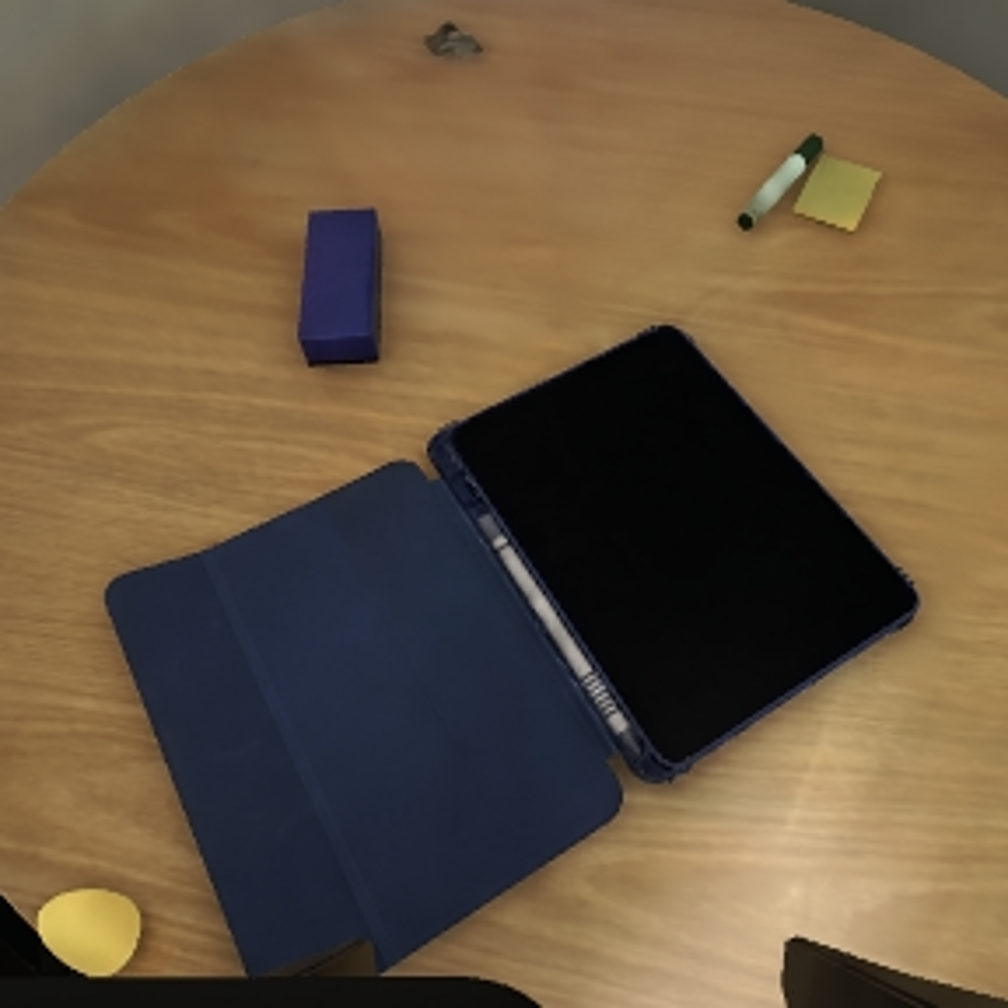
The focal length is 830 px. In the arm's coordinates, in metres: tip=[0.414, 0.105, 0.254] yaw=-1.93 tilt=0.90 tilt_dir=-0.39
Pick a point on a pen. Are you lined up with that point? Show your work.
Pen: at (537, 596)
Going straight down, the gripper lands at: (561, 975)
Gap right in the image ~ -0.012 m
Gap up in the image ~ 0.189 m
Image right, in the arm's axes = (cos(yaw), sin(yaw)) = (cos(-1.93), sin(-1.93)) = (-0.352, -0.936)
Image up, in the arm's axes = (-sin(yaw), cos(yaw)) = (0.936, -0.352)
Move = gap right * image right + gap up * image up = -0.012 * (-0.352, -0.936) + 0.189 * (0.936, -0.352) = (0.181, -0.055) m
Target = tip + move = (0.414, 0.105) + (0.181, -0.055) = (0.595, 0.050) m
Distance to move = sqrt(0.181**2 + (-0.055)**2) = 0.189 m
Lined up (within 0.02 m)? 0.189 >= 0.02, so no
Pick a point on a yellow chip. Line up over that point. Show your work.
Yellow chip: at (106, 946)
Going straight down, the gripper lands at: (561, 975)
Gap right in the image ~ -0.212 m
Gap up in the image ~ 0.013 m
Image right, in the arm's axes = (cos(yaw), sin(yaw)) = (cos(-1.93), sin(-1.93)) = (-0.352, -0.936)
Image up, in the arm's axes = (-sin(yaw), cos(yaw)) = (0.936, -0.352)
Move = gap right * image right + gap up * image up = -0.212 * (-0.352, -0.936) + 0.013 * (0.936, -0.352) = (0.087, 0.194) m
Target = tip + move = (0.414, 0.105) + (0.087, 0.194) = (0.501, 0.299) m
Distance to move = sqrt(0.087**2 + 0.194**2) = 0.213 m
Lined up before moving (within 0.02 m)? 0.213 >= 0.02, so no
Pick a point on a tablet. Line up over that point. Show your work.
Tablet: at (705, 579)
Going straight down, the gripper lands at: (561, 975)
Gap right in the image ~ 0.085 m
Gap up in the image ~ 0.200 m
Image right, in the arm's axes = (cos(yaw), sin(yaw)) = (cos(-1.93), sin(-1.93)) = (-0.352, -0.936)
Image up, in the arm's axes = (-sin(yaw), cos(yaw)) = (0.936, -0.352)
Move = gap right * image right + gap up * image up = 0.085 * (-0.352, -0.936) + 0.200 * (0.936, -0.352) = (0.157, -0.150) m
Target = tip + move = (0.414, 0.105) + (0.157, -0.150) = (0.571, -0.045) m
Distance to move = sqrt(0.157**2 + (-0.150)**2) = 0.217 m
Lined up before moving (within 0.02 m)? 0.217 >= 0.02, so no
